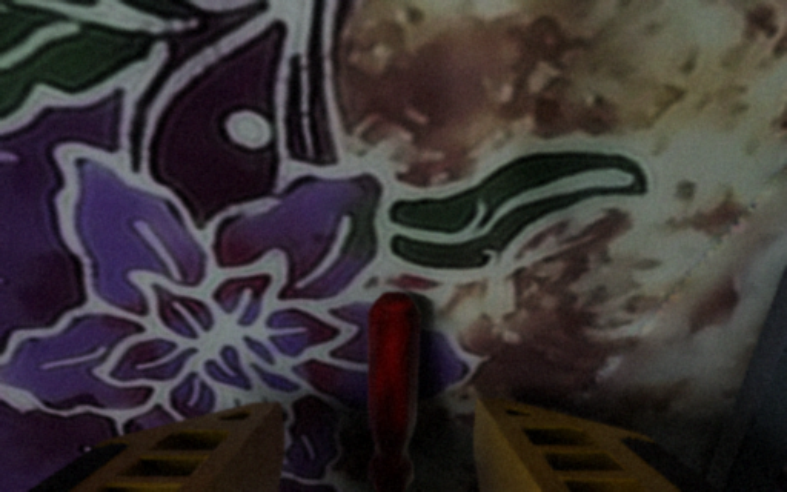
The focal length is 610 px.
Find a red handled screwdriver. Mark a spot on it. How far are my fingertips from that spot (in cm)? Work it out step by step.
Where the fingertips would meet: at (381, 426), depth ≈ 13.5 cm
Red handled screwdriver: at (386, 368), depth ≈ 12.5 cm
Ahead = object depth − fingertip depth = 12.5 − 13.5 = -1.0 cm
Right of the fingertips ≈ 0.1 cm
Down from the fingertips ≈ -1.5 cm
Total distance = √(ahead² + right² + down²) = √((-1.0)² + 0.1² + (-1.5)²) = 1.8 cm
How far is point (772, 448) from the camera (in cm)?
12.6
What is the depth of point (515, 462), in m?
0.098
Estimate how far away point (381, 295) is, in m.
0.123
